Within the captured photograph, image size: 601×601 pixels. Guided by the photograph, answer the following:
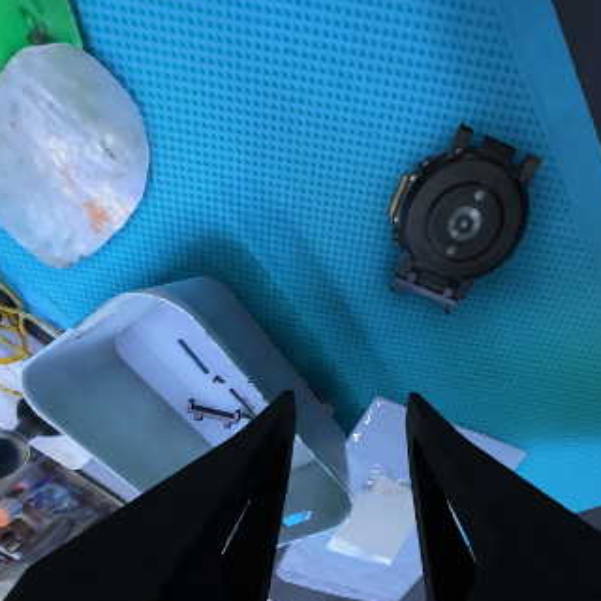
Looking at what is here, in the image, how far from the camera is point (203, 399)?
0.182 metres

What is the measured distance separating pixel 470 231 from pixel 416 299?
38 mm

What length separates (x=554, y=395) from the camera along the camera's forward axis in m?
0.142

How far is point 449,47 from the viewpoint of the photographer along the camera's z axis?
112 millimetres

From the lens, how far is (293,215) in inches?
5.55

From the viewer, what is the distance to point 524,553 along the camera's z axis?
0.122ft

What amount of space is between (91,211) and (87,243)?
0.014 m

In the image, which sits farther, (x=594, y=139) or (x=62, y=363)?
(x=62, y=363)

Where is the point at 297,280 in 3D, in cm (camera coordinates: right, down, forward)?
(0.1, -0.6, 15.1)

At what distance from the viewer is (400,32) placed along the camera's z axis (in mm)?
114

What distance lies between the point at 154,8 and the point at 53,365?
13.2 centimetres

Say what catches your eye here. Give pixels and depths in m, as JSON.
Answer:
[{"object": "grey blue parts tray", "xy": [74, 382], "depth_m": 0.161}]

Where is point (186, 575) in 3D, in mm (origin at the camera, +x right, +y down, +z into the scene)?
(-15, 38, 44)

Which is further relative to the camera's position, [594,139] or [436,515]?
[594,139]

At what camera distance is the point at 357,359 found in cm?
15.8

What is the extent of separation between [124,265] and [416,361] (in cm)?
13.8

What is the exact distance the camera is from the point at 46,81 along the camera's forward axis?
0.140 metres

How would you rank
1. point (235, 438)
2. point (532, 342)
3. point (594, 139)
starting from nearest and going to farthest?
1. point (235, 438)
2. point (594, 139)
3. point (532, 342)
